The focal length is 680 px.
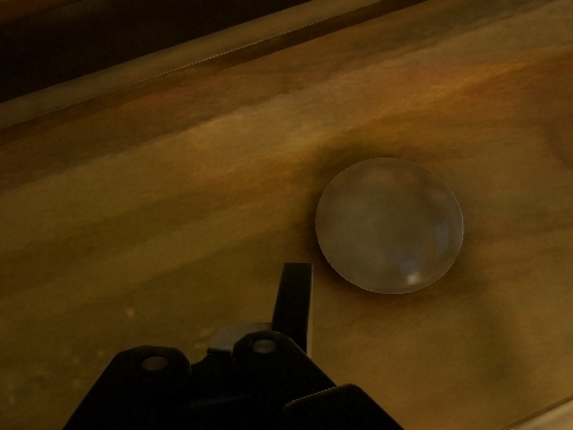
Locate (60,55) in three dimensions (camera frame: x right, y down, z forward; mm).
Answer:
(-168, -119, 511)

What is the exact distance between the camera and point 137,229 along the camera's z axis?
0.230 meters

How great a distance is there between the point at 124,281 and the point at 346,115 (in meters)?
0.098

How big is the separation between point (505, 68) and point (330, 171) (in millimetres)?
81

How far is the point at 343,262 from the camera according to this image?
0.667 ft

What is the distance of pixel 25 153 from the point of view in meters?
0.250

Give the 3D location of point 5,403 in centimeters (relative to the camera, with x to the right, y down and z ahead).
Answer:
(-8.4, 5.7, 20.7)

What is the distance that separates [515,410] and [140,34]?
0.419 meters

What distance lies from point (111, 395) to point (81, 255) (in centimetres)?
12.8

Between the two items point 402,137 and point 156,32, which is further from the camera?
point 156,32

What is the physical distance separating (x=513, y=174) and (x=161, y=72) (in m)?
0.148

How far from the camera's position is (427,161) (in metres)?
0.237

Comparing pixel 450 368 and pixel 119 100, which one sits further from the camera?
pixel 119 100

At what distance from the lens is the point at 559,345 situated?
20.8 cm

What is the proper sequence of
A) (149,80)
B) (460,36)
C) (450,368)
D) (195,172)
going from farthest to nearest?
(149,80)
(460,36)
(195,172)
(450,368)

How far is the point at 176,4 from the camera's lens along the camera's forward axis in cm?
51.1

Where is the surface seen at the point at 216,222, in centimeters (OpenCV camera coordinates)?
(-2.4, 0.3, 23.0)

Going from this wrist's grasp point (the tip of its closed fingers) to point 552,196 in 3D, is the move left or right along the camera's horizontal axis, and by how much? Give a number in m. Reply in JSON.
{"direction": "right", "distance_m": 0.051}

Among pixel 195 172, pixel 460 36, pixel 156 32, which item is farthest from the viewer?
pixel 156 32

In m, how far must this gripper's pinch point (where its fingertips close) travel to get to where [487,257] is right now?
0.057

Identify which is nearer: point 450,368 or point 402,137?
point 450,368

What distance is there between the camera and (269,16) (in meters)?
0.296

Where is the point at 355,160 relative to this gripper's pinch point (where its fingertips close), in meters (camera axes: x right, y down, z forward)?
(-0.017, -0.038, 0.068)

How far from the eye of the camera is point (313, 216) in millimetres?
230

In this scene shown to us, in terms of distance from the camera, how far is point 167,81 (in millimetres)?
289

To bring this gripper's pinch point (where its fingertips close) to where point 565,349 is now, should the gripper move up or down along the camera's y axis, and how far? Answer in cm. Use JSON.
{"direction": "down", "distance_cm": 2.3}

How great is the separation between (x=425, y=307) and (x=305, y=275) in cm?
7.6
